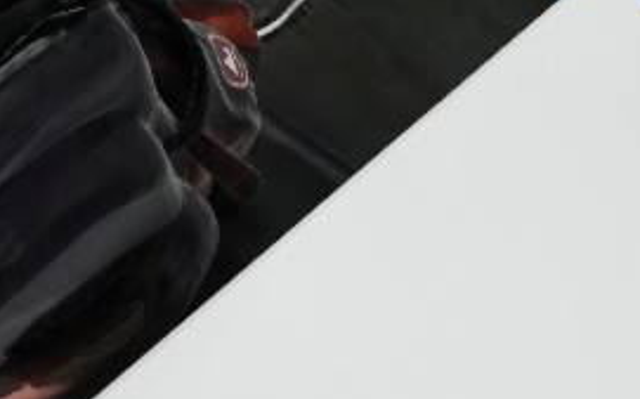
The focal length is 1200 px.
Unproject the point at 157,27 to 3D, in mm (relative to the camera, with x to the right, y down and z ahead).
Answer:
(-121, -129, 901)

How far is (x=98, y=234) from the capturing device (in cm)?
72.4

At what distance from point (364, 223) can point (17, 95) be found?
265mm

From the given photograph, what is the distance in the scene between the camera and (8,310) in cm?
71.1

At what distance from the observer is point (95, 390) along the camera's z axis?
89.3 cm

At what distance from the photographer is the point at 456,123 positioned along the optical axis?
818 millimetres

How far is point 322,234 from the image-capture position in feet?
2.629

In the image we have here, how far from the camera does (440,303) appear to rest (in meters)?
0.795

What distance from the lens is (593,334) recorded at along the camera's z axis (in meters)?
0.793

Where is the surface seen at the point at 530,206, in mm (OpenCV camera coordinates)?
(143, 5, 809)

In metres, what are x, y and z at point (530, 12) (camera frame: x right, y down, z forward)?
(0.283, -0.251, 1.602)

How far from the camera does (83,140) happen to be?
27.18 inches

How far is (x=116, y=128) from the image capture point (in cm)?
70.7
